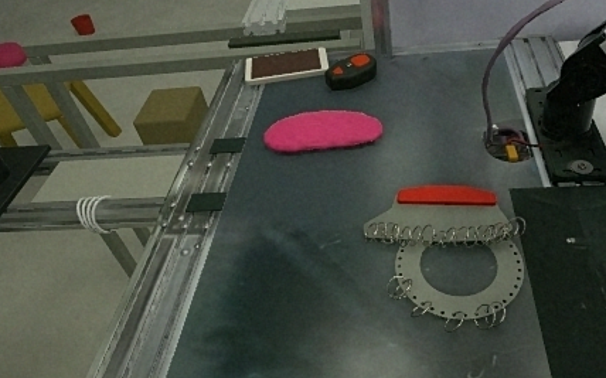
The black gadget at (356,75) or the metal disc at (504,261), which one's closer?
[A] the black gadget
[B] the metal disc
B
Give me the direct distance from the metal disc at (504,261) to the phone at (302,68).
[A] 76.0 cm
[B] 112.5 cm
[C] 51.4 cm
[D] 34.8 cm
C
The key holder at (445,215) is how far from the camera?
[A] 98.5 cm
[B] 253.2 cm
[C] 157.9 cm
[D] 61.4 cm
D
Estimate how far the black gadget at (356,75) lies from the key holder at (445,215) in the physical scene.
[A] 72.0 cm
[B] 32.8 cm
B
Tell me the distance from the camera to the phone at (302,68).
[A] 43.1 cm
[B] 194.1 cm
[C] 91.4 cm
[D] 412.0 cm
C
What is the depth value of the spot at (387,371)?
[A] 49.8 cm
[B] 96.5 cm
A
